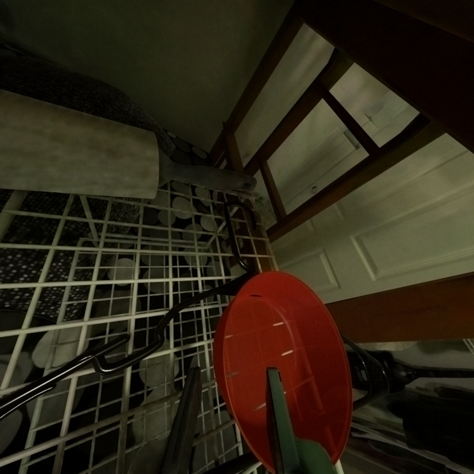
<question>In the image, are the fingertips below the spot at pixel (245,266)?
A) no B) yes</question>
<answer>B</answer>
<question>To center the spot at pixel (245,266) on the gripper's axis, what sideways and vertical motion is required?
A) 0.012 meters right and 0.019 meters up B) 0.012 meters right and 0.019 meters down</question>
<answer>A</answer>
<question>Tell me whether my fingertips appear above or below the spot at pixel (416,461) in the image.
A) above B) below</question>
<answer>A</answer>
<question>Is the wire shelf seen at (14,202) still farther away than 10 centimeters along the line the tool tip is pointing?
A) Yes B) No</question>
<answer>B</answer>
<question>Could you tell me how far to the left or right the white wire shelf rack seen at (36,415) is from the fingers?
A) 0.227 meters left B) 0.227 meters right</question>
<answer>A</answer>
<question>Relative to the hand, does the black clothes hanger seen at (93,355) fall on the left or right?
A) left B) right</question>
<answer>A</answer>
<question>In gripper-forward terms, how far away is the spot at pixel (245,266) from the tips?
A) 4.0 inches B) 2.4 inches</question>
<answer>A</answer>
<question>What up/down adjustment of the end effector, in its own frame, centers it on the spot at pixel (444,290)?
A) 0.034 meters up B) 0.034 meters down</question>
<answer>B</answer>
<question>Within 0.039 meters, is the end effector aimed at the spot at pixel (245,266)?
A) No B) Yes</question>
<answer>B</answer>
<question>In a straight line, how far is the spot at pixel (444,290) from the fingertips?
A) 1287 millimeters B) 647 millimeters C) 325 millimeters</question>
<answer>C</answer>
